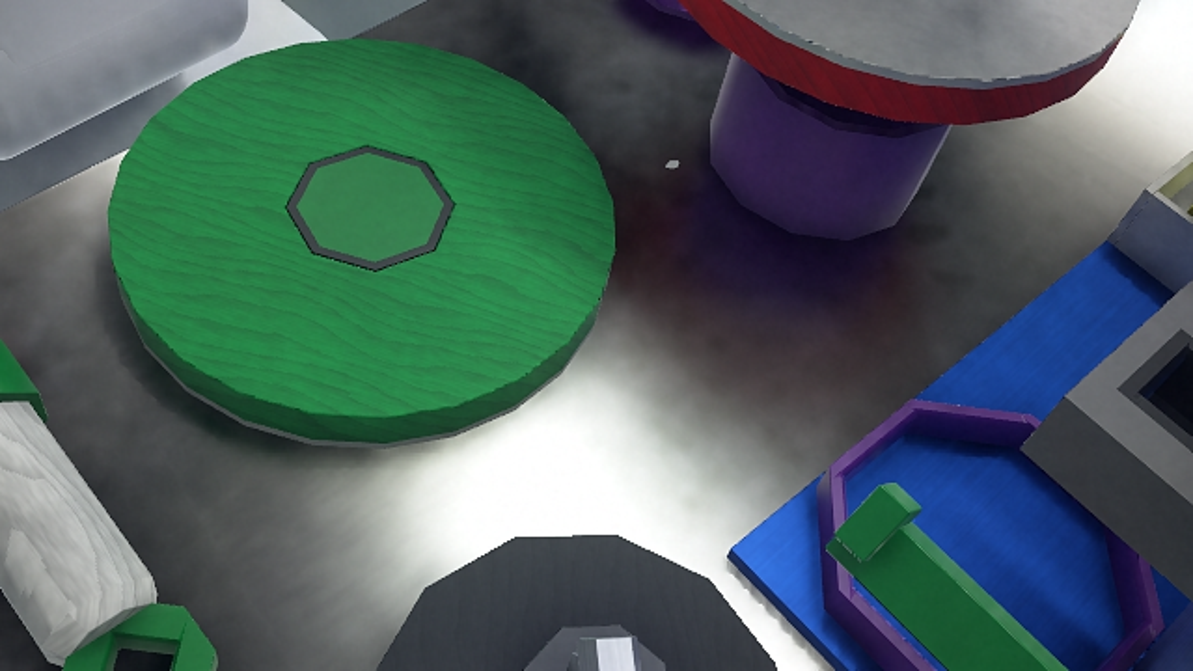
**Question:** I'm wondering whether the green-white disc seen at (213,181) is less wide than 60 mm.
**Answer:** No.

